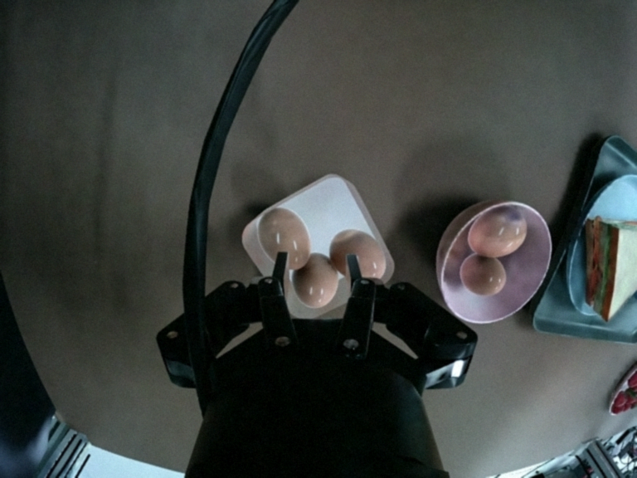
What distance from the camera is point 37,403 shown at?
35.9 centimetres

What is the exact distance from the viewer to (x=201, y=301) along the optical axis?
87 mm

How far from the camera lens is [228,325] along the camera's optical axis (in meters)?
0.17

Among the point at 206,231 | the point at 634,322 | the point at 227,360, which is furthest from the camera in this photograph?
the point at 634,322

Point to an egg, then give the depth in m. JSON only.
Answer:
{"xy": [314, 279], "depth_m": 0.247}

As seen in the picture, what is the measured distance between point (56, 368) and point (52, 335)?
0.08 meters

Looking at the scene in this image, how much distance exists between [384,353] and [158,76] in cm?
27.7

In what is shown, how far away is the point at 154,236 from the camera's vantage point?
0.29 m

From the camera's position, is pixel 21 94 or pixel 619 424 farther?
pixel 619 424

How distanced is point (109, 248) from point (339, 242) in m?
0.24

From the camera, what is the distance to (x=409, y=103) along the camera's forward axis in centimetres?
24.8

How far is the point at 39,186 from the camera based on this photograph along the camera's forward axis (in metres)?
0.27

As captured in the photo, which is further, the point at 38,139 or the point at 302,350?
the point at 38,139

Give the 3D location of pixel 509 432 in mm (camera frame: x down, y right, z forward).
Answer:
(338, 333, 421)

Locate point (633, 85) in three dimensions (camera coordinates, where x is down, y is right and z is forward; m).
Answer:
(-0.187, 0.383, 0.224)

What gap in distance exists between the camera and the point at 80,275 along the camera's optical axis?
0.30 meters

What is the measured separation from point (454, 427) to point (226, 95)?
513mm

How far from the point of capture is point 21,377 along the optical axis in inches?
13.05
